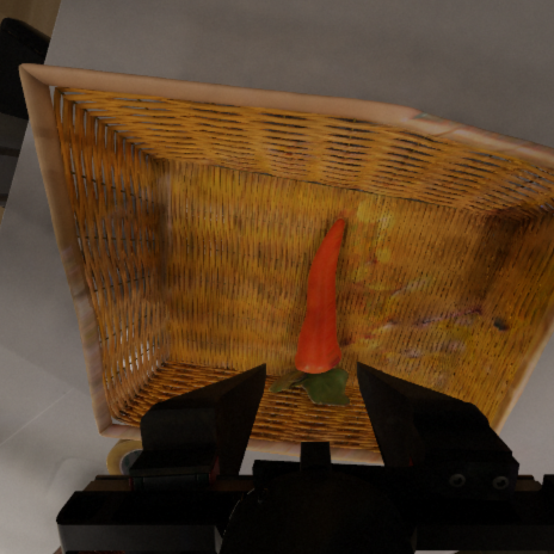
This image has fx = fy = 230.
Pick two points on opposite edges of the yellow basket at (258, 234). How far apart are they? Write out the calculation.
Actual span ≈ 31.4 cm
Edge pixels: (290, 456), (330, 95)
Apparent span = sqrt((330 - 290)^2 + (456 - 95)^2) = 363 px
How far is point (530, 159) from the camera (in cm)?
14.6
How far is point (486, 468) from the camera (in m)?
0.075
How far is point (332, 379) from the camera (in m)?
0.241
